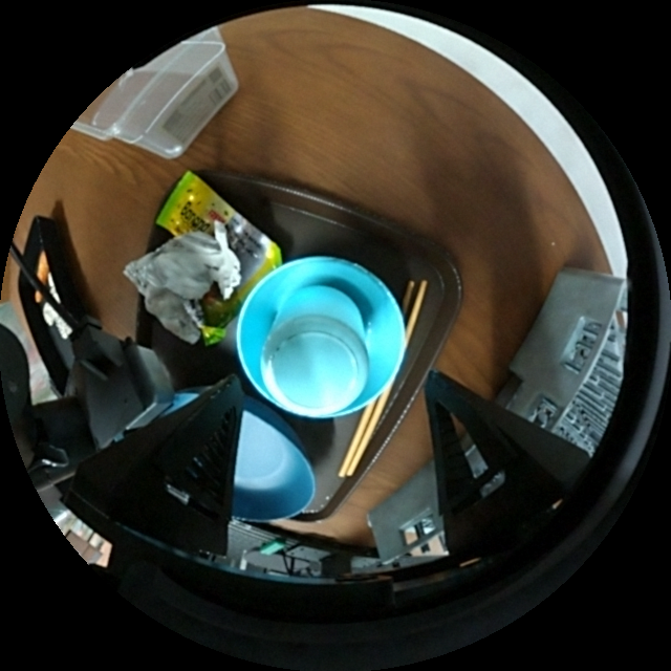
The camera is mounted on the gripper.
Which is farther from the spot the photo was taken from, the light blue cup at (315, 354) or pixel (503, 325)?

pixel (503, 325)

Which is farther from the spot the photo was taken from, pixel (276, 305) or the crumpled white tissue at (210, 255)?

pixel (276, 305)

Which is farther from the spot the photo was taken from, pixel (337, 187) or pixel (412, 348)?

pixel (412, 348)

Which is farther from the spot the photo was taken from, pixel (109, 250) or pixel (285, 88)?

pixel (109, 250)

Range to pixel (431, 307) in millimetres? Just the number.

201

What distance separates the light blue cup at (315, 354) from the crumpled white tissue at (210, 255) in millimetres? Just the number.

110

